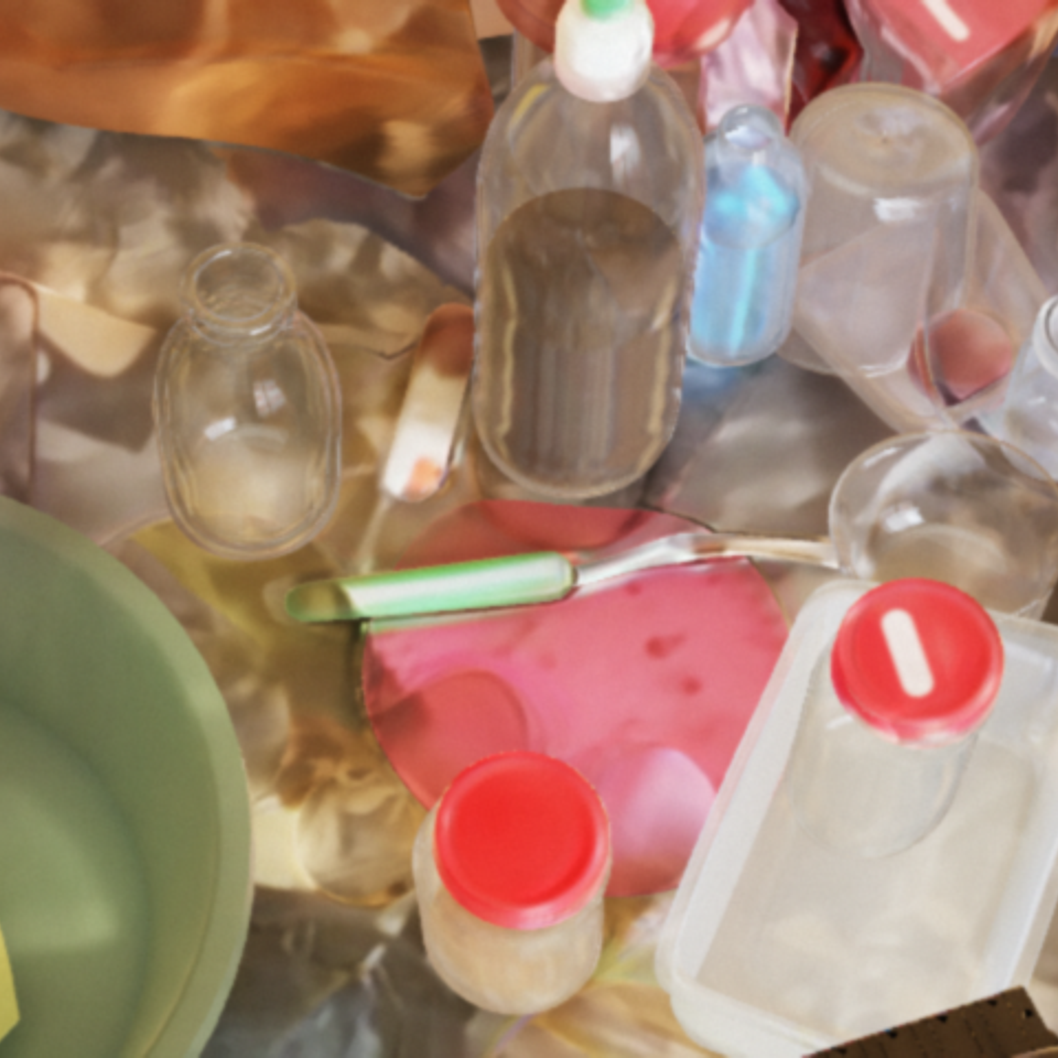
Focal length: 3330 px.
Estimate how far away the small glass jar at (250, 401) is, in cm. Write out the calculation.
True size ~ 6.9 cm
Edges: (152, 401), (341, 401)
Apparent size = 341 - 152 = 189 px
Distance = focal length * true size / apparent size = 3330 * 6.9 / 189 = 121.6 cm
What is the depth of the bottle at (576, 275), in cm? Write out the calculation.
True size ~ 7.7 cm
Edges: (476, 269), (694, 283)
Apparent size = sqrt((694 - 476)**2 + (283 - 269)**2) = 218 px
Distance = focal length * true size / apparent size = 3330 * 7.7 / 218 = 117.6 cm
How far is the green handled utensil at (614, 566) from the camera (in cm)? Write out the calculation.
True size ~ 20.5 cm
Edges: (284, 605), (822, 543)
Apparent size = sqrt((822 - 284)**2 + (605 - 543)**2) = 542 px
Distance = focal length * true size / apparent size = 3330 * 20.5 / 542 = 126.0 cm
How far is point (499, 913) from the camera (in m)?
1.082
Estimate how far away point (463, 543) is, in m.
1.266
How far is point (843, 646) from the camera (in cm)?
112.0
